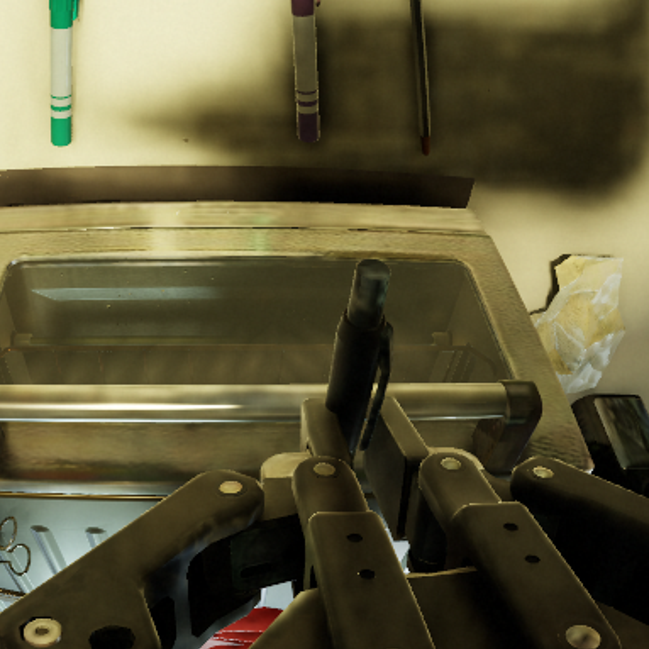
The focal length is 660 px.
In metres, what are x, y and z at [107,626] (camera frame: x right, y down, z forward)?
(-0.028, 0.040, 0.076)

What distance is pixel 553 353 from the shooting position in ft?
2.10

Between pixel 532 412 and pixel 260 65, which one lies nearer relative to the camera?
pixel 532 412

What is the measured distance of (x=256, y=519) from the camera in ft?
0.37

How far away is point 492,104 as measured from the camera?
44.1 cm

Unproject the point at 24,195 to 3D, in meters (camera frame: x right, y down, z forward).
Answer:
(-0.216, -0.097, 0.437)

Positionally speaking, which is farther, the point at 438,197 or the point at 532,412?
the point at 438,197

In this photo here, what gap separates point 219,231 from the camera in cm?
41.3

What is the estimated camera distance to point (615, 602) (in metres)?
0.11

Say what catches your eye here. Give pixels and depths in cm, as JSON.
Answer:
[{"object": "pen", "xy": [360, 355], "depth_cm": 14.0}]

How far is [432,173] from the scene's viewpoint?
47.8 cm

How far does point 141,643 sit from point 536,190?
490 millimetres

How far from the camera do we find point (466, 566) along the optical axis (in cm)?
10.2

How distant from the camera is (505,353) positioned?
36.2cm

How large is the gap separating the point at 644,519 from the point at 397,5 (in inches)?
14.24

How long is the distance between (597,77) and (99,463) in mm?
418

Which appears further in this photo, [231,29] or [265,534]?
[231,29]

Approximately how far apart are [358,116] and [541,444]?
0.819ft
